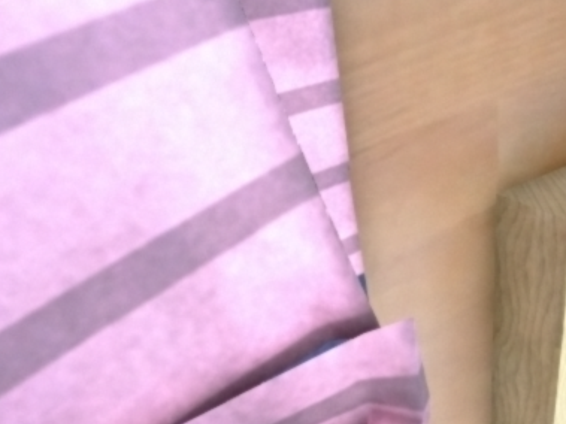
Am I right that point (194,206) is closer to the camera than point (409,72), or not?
Yes.
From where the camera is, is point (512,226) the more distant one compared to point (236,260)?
Yes.
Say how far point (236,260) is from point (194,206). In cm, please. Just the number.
1.1
